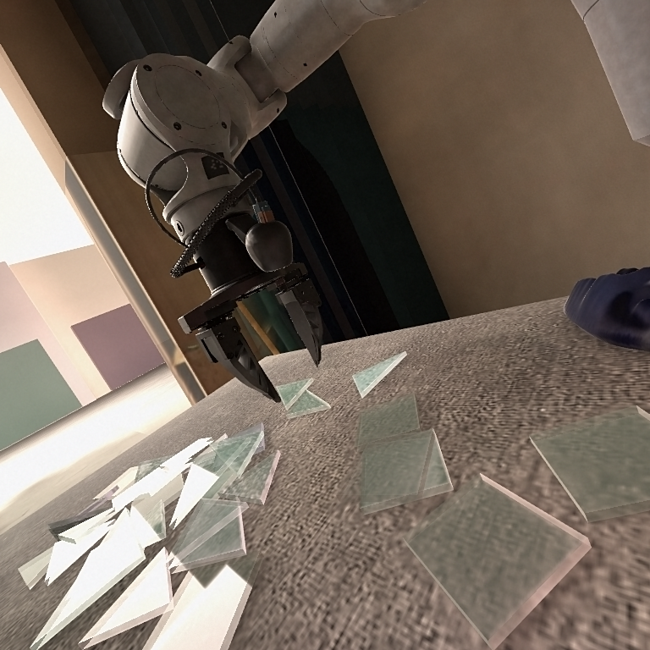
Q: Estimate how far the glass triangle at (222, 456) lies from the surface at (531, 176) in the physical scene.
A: About 1.95 metres
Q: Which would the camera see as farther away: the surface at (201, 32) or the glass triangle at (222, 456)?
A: The surface at (201, 32)
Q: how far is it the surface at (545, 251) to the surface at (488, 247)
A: About 0.28 metres
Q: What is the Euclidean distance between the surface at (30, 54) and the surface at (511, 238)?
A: About 2.26 metres
